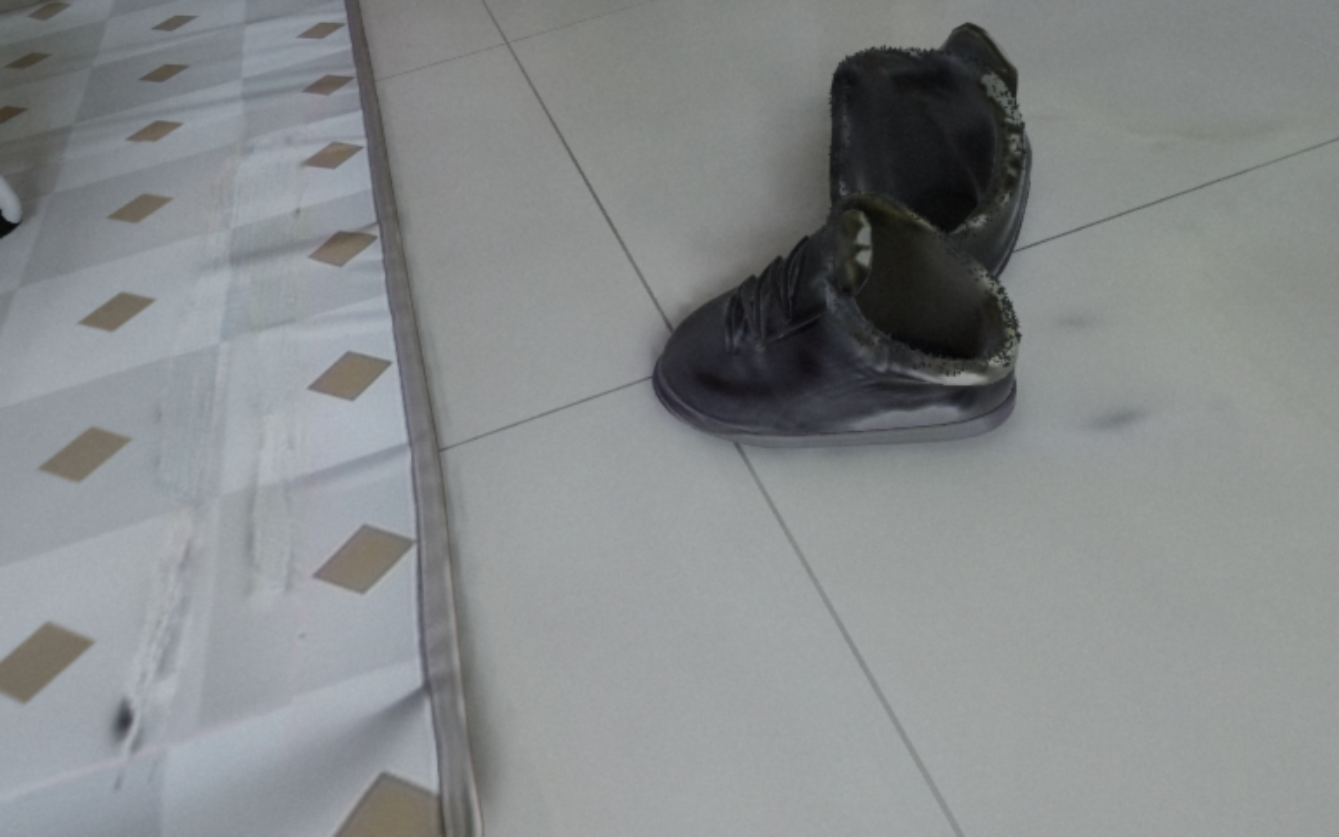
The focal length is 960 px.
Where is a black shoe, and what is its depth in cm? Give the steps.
Pixel: (926, 335)
Endpoints: (685, 319), (1019, 319)
Span in pixels = 1019 − 685 = 334 px
Actual span ≈ 19.8 cm
Depth = focal length × actual span ÷ span in pixels = 960 × 19.8 ÷ 334 = 56.9 cm
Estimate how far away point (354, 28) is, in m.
1.14
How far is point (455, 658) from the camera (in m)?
0.48
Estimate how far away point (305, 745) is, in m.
0.46
